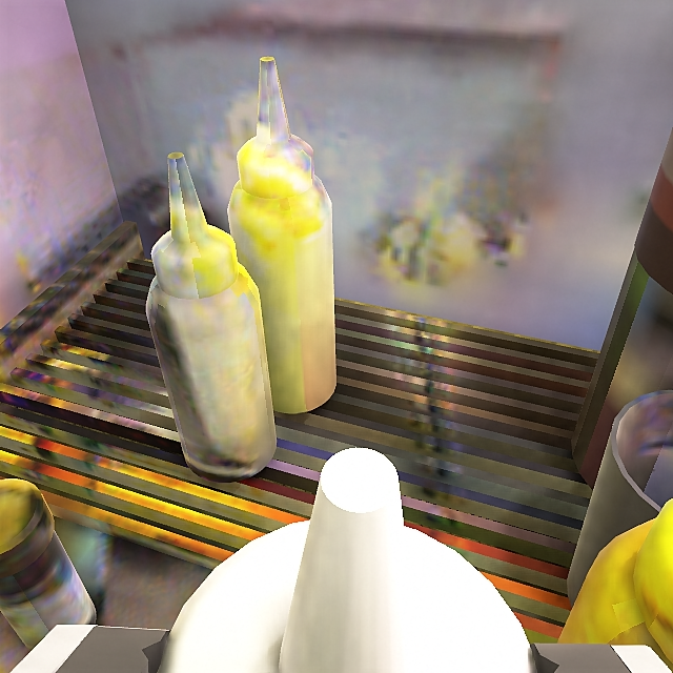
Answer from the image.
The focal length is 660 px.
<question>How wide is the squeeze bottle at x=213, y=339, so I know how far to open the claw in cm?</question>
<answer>5.0 centimetres.</answer>
